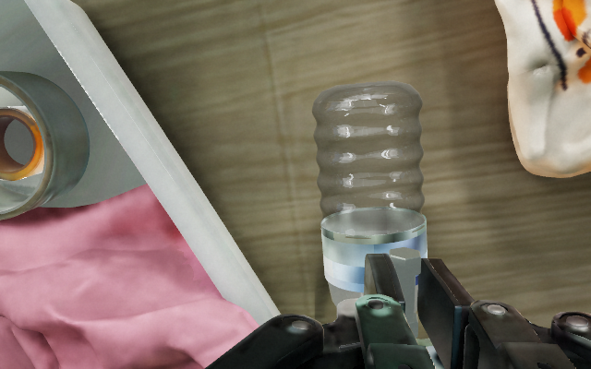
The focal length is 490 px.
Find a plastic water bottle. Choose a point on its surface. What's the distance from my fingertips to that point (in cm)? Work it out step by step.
Where the fingertips would meet: at (401, 282), depth: about 16.8 cm
Plastic water bottle: at (379, 145), depth: about 25.2 cm
Forward = object depth - fingertip depth = 25.2 - 16.8 = 8.4 cm
Right of the fingertips: about 0.7 cm
Down from the fingertips: about -5.4 cm
Straight-line distance = sqrt(forward^2 + right^2 + down^2) = sqrt(8.4^2 + 0.7^2 + (-5.4)^2) = 10.0 cm
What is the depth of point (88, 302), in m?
0.233
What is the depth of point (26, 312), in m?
0.228
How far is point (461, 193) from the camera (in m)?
0.316
